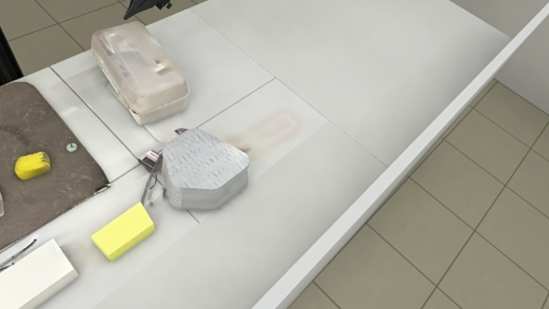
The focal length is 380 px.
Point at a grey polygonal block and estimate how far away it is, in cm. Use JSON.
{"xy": [215, 171], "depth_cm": 84.8}
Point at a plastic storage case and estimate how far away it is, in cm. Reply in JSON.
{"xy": [131, 79], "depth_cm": 93.1}
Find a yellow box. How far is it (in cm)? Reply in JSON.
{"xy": [132, 232], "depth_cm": 79.9}
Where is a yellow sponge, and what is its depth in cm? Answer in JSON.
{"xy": [25, 166], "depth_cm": 85.5}
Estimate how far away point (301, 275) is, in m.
0.54
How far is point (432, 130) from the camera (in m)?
0.75
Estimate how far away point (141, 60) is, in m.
0.97
